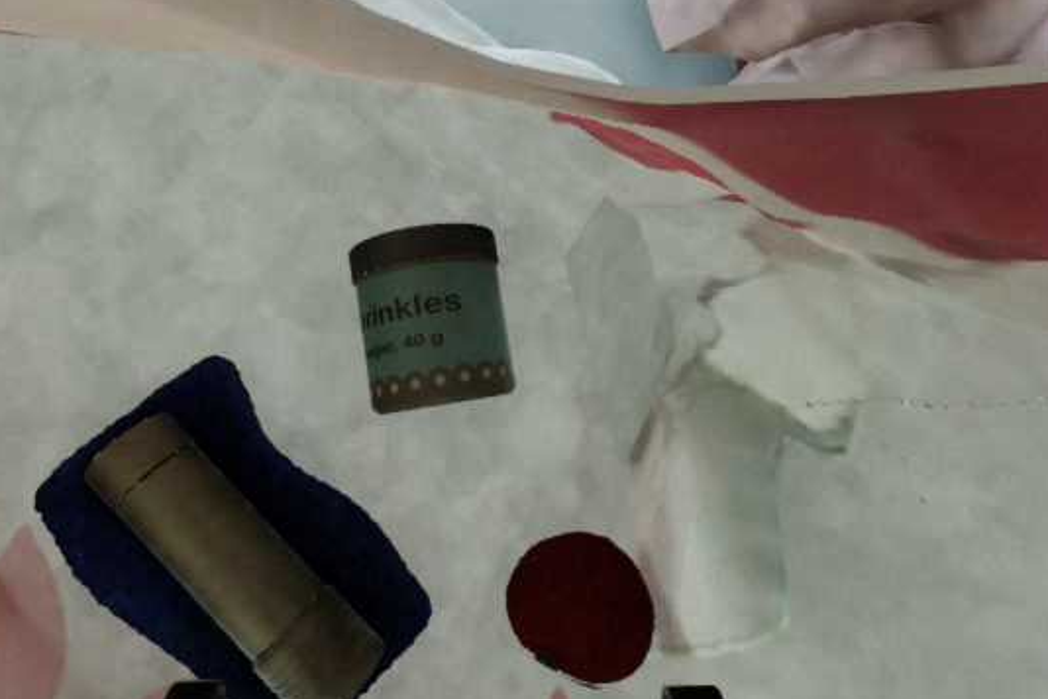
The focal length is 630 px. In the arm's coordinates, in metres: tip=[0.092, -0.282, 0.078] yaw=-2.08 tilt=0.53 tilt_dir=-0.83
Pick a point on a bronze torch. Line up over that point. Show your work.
Bronze torch: pixel (328, 660)
Spot straight below the gripper: (403, 565)
Gap right in the picture ≈ -0.021 m
Gap up in the picture ≈ -0.018 m
Picture right, in the arm's axes = (cos(yaw), sin(yaw)) = (cos(-2.08), sin(-2.08)) = (-0.487, -0.873)
Picture up, in the arm's axes = (-sin(yaw), cos(yaw)) = (0.873, -0.487)
Move = gap right × picture right + gap up × picture up = -0.021 × (-0.487, -0.873) + (-0.018) × (0.873, -0.487) = (-0.005, 0.027) m
Goal = tip + move = (0.092, -0.282) + (-0.005, 0.027) = (0.087, -0.255) m
Distance to move = √((-0.005)² + 0.027²) = 0.027 m
Lined up before moving (within 0.02 m)? 0.027 ≥ 0.02, so no
